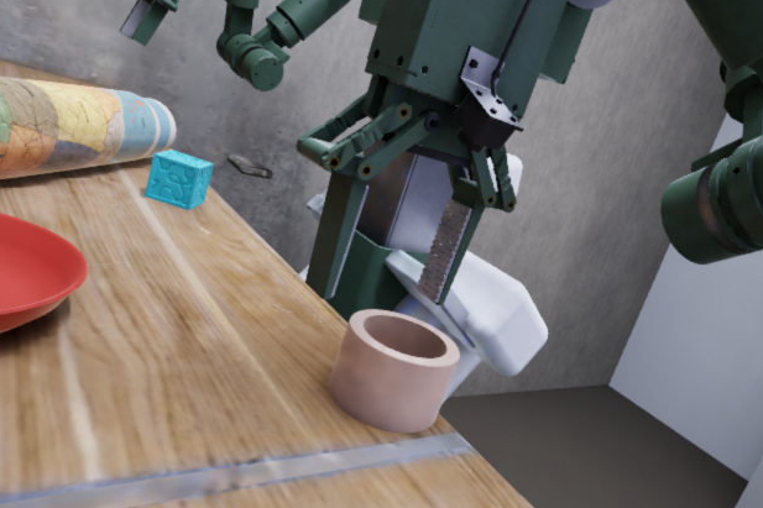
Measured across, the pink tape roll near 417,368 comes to 7.7 centimeters.
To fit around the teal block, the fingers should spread 6.8 centimeters.
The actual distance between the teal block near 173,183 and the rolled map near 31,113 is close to 15.1 centimeters.
